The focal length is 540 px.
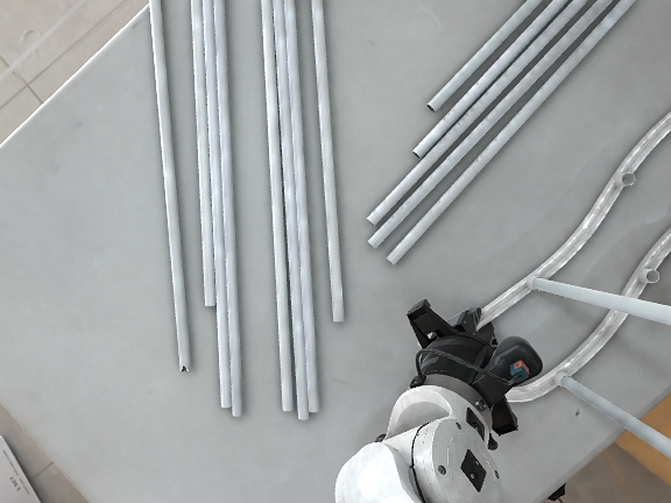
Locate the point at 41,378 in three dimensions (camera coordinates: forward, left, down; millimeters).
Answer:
(611, 342, 148)

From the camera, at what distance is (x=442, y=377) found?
0.446 metres

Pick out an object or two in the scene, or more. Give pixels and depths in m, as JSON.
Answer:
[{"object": "loose white pole", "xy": [273, 117], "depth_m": 0.590}]

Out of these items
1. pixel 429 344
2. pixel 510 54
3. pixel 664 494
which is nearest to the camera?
pixel 429 344

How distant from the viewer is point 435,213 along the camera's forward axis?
59.3 centimetres

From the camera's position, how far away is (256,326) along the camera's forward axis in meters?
0.609

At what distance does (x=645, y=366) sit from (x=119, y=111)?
2.160 feet

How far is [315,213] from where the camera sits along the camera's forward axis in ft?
1.986

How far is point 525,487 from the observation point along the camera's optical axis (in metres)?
0.616

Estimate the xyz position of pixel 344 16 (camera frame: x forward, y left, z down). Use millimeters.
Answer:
(598, -9, -262)

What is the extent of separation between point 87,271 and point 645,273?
616mm

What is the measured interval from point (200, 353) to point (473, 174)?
367mm

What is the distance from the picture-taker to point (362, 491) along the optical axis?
13.63 inches

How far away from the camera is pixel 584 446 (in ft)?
2.016

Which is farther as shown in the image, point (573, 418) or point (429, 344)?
point (573, 418)

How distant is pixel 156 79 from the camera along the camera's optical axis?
590 millimetres

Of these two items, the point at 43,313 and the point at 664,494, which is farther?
the point at 664,494

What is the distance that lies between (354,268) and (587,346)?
0.882ft
